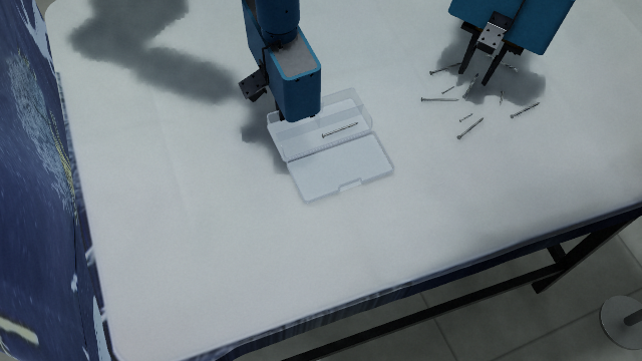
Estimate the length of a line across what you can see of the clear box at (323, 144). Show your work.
Real size ~ 13.5 cm
Edges: (282, 160), (371, 127)
Apparent size = sqrt((371 - 282)**2 + (160 - 127)**2) = 95 px
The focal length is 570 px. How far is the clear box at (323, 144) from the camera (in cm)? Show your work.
Depth = focal length * real size / apparent size = 570 * 13.5 / 95 = 81.0 cm
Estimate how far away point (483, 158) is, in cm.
81.1
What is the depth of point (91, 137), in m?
0.780
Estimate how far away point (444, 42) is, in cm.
91.5
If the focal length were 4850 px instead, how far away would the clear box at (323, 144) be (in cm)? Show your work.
Depth = focal length * real size / apparent size = 4850 * 13.5 / 95 = 689.2 cm
